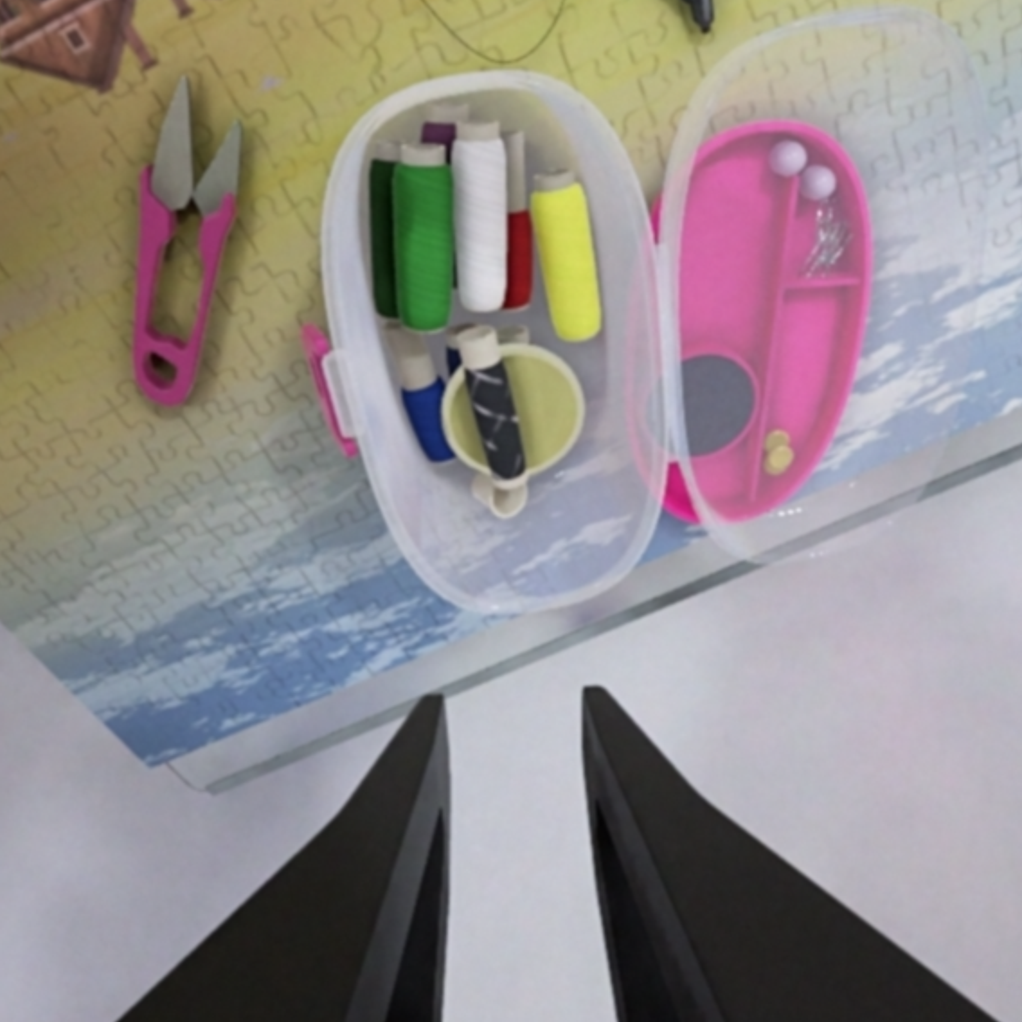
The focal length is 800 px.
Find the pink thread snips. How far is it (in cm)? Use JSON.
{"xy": [170, 168], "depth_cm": 22.8}
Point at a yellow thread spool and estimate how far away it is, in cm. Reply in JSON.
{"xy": [562, 229], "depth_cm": 23.5}
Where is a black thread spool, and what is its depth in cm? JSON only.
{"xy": [481, 353], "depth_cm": 23.7}
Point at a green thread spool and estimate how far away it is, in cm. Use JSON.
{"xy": [432, 184], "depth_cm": 21.4}
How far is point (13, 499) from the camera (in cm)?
28.1
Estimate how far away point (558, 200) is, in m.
0.232
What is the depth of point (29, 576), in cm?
29.6
